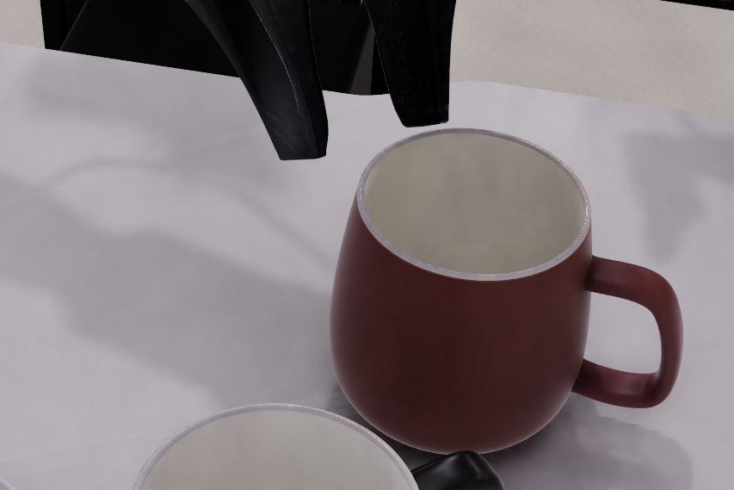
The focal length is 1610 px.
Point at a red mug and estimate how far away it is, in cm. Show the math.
Pixel: (421, 351)
Opposite edges: (448, 128), (533, 433)
Size in the image = sqrt((533 - 448)^2 + (433 - 128)^2) = 317 px
Real size ≈ 11.1 cm
Distance = focal length * real size / size in the image = 1610 * 11.1 / 317 = 56.4 cm
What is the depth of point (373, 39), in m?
1.35
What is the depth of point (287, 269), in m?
0.64
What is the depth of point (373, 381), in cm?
55.1
